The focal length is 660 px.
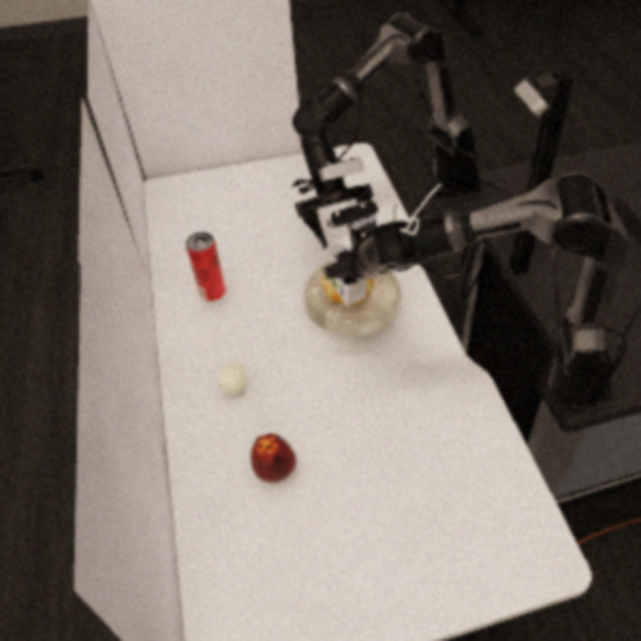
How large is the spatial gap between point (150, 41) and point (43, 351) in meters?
1.266

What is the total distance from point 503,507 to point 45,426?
1.558 metres

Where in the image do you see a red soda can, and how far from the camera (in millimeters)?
(212, 278), 1333 millimeters

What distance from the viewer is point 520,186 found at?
1.550 m

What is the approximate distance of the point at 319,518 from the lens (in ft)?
3.476

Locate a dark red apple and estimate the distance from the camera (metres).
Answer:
(270, 460), 1.053 metres

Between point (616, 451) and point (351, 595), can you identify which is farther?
point (616, 451)

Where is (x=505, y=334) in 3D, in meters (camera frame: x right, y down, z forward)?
(0.450, 0.032, 1.564)

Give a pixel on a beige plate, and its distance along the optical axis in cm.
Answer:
(347, 325), 128.8 cm

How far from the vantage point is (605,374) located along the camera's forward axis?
42.13 inches

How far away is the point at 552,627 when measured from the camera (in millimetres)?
1619

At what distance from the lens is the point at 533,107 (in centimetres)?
101.2

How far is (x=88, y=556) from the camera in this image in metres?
0.616

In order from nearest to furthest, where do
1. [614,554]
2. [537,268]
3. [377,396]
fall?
[377,396] → [537,268] → [614,554]

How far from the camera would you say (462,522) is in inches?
40.80

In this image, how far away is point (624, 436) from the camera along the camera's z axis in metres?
1.465

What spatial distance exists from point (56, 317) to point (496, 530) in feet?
6.152

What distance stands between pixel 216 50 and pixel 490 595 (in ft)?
4.017

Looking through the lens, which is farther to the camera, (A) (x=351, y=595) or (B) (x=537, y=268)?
(B) (x=537, y=268)

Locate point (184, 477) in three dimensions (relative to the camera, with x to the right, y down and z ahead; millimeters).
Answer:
(-221, 259, 1124)
